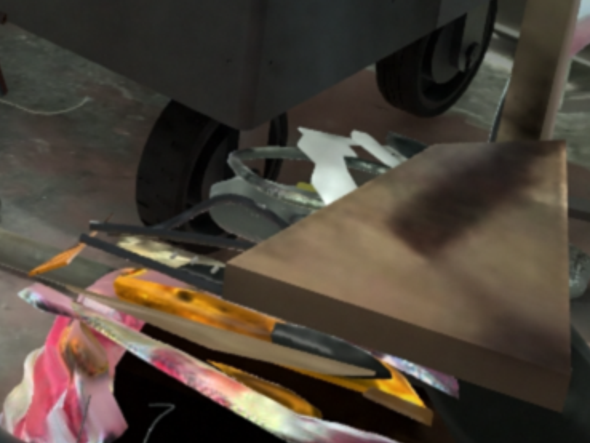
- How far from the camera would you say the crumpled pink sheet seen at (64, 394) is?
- 1.124 m
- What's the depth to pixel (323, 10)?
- 1.358 m
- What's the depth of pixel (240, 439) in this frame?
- 1.075 m
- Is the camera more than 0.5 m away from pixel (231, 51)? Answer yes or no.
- yes
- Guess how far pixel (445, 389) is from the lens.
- 1.092 m
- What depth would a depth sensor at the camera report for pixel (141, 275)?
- 1.140 m
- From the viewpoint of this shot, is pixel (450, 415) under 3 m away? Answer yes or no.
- yes
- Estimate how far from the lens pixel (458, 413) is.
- 1.149 m
